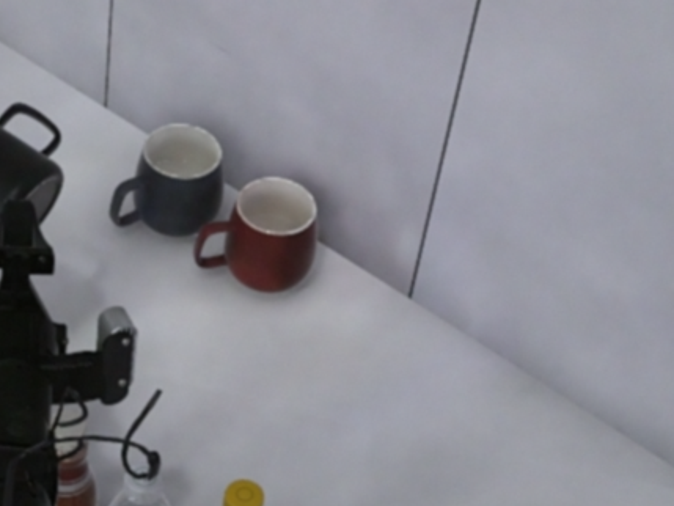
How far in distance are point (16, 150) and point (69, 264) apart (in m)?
0.348

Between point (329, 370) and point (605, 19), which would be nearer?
point (605, 19)

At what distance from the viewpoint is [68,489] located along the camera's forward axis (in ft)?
5.449

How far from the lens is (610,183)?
1758 mm

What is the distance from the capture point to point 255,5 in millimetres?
1915

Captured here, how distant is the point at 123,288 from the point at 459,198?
346 mm

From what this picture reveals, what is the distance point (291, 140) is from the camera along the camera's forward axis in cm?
199.0

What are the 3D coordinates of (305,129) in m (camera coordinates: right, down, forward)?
(-0.031, -0.121, 1.968)

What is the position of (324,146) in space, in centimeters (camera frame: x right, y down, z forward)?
(-1.2, -10.4, 196.5)

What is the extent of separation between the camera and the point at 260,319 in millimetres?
1963

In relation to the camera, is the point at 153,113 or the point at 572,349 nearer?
the point at 572,349

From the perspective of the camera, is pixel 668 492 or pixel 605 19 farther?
pixel 668 492

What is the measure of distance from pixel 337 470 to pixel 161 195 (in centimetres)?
33.6

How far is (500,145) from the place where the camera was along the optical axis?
1816 millimetres

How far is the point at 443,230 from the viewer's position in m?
1.924

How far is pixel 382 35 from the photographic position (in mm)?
1833

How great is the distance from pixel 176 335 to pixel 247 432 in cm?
13.4

